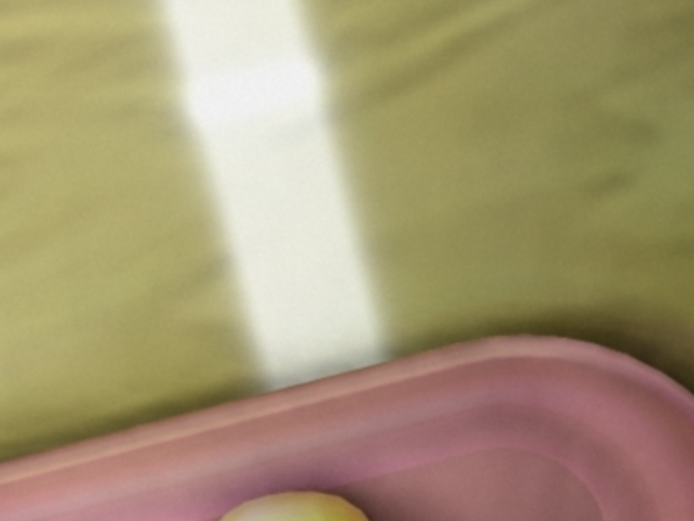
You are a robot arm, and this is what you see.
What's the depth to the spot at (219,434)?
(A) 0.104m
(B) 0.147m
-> (B)
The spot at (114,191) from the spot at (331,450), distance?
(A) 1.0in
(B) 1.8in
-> (B)
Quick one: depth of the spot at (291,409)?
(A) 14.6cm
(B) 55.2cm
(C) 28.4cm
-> (A)
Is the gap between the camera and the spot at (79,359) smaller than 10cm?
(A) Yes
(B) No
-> (B)
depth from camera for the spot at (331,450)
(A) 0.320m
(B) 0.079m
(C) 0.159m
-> (C)
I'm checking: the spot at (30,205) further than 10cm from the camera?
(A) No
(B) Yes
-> (B)
